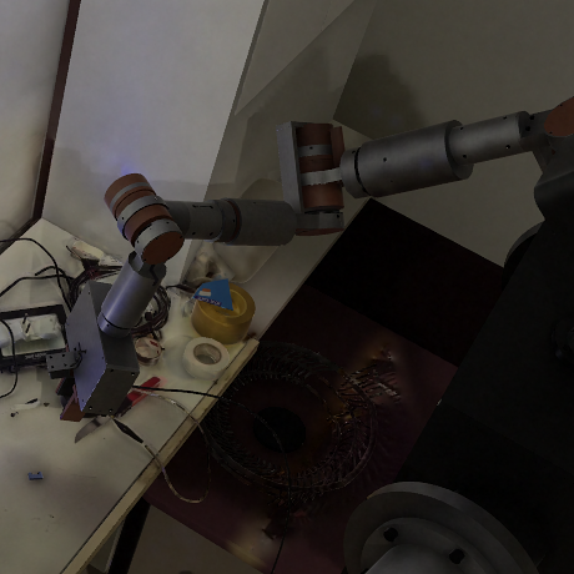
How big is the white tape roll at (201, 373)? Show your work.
Real size ≈ 6.4 cm
Opposite edges: (184, 351), (226, 365)
Size in pixels = sqrt((226 - 184)^2 + (365 - 351)^2) = 44 px
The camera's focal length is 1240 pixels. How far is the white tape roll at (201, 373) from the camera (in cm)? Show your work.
Distance = focal length * real size / size in pixels = 1240 * 6.4 / 44 = 180.4 cm
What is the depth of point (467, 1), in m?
2.367
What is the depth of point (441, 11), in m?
2.405
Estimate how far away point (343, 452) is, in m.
2.090
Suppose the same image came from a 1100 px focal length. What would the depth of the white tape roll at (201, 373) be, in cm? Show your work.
Distance = focal length * real size / size in pixels = 1100 * 6.4 / 44 = 160.0 cm
